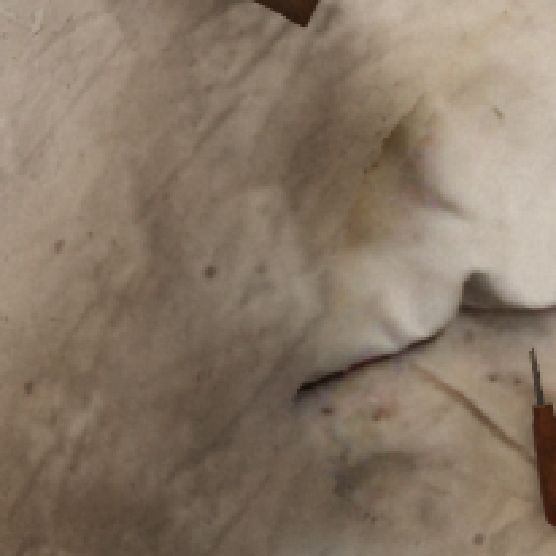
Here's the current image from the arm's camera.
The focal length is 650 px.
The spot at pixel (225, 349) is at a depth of 26.8 centimetres.
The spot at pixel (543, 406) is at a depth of 24.9 centimetres.
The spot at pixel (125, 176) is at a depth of 27.7 centimetres.
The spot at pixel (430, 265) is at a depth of 24.1 centimetres.
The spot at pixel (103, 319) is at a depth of 27.8 centimetres.
